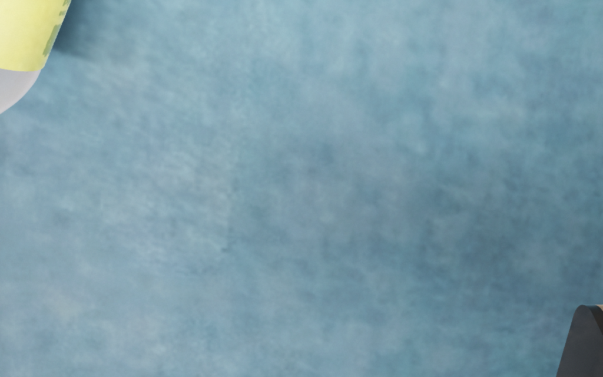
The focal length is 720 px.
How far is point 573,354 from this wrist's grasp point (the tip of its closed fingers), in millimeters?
43

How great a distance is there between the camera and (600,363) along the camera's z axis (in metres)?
0.093

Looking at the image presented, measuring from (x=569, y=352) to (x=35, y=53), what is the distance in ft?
0.609

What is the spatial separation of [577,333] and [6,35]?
181 mm

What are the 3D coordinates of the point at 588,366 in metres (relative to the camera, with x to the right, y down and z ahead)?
(0.039, 0.024, 0.097)

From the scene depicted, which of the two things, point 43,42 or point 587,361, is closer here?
point 587,361

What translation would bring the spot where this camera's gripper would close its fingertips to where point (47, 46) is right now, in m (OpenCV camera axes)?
(-0.078, -0.066, 0.122)

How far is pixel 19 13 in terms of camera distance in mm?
212

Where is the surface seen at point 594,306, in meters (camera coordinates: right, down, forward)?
(0.040, 0.016, 0.097)

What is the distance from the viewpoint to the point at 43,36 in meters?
0.226

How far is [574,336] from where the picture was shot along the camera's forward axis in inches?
4.01

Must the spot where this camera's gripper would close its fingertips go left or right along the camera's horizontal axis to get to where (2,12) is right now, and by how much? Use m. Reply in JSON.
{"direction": "left", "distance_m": 0.083}

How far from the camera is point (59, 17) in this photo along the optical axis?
0.230m

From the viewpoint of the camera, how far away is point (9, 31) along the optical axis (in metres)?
0.213

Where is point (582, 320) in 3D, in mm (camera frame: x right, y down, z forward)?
(39, 18, 99)

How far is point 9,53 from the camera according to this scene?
21.7 centimetres

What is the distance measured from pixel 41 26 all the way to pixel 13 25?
0.011 m

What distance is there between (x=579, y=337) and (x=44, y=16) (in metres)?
0.184

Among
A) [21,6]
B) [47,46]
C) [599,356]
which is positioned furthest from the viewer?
[47,46]

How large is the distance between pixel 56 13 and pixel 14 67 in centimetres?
2.2

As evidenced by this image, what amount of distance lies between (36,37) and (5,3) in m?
0.017

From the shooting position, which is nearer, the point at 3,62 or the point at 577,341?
the point at 577,341

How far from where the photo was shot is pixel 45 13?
220mm

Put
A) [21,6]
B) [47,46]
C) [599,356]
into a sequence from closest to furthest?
1. [599,356]
2. [21,6]
3. [47,46]

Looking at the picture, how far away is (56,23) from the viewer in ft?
0.755
